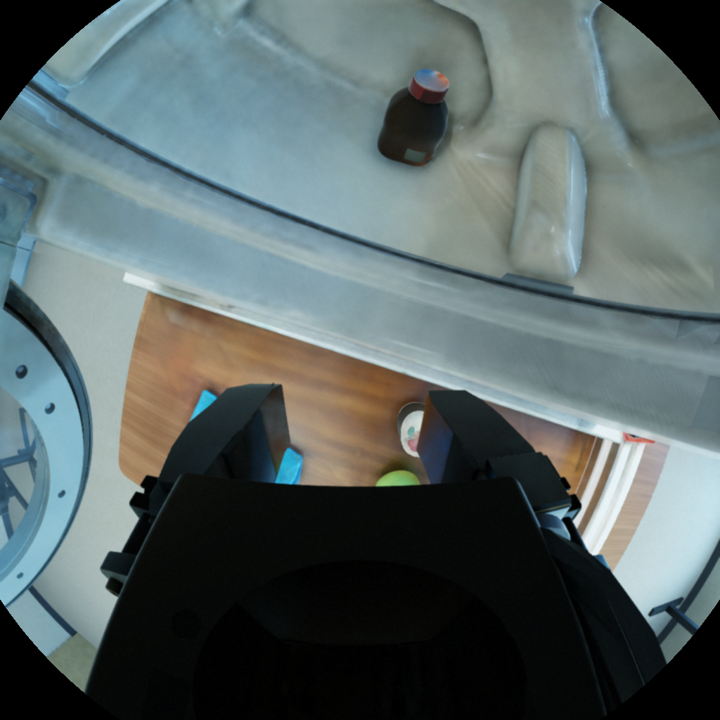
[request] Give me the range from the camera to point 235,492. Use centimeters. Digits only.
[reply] 1.8
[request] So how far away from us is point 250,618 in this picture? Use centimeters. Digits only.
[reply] 2.8
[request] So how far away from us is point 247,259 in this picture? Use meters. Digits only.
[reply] 0.125
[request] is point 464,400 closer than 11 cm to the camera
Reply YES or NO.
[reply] YES
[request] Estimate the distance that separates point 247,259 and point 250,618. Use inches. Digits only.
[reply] 5.2
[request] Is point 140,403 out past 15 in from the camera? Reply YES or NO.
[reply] NO
